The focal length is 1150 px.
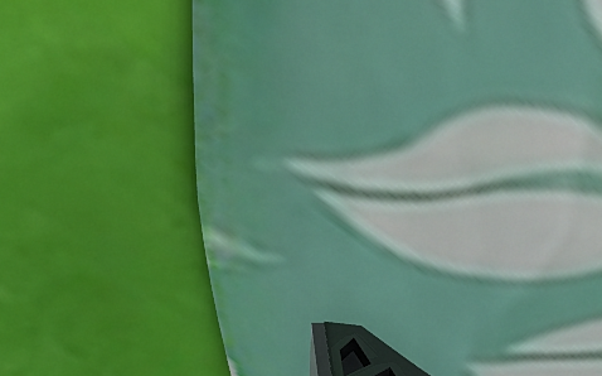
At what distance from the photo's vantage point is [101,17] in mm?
130

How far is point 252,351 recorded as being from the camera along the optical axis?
0.15m

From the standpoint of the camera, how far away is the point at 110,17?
0.13 m

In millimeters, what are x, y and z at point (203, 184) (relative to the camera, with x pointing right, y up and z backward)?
(-12, 0, -140)

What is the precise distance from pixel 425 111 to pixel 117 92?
0.118 ft

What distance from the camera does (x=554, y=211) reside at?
0.458ft

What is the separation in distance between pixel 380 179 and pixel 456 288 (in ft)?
0.06

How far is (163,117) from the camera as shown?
0.451 ft

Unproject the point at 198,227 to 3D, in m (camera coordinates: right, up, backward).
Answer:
(-0.013, -0.005, -0.146)

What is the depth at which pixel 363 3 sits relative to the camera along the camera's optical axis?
125mm

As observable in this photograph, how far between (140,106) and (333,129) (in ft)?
0.08

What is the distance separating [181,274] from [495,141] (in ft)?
0.14

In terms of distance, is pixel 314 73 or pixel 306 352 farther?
pixel 306 352

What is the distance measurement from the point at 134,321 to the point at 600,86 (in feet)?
0.22

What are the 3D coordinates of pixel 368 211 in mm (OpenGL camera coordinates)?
(8, -3, -139)

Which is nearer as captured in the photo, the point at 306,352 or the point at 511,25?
the point at 511,25

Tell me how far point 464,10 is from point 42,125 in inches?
2.03

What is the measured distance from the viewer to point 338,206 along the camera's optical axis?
0.456 feet

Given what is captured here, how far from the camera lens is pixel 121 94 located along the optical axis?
13.5cm

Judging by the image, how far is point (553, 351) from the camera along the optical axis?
0.498 feet

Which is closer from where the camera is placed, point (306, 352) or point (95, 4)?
point (95, 4)
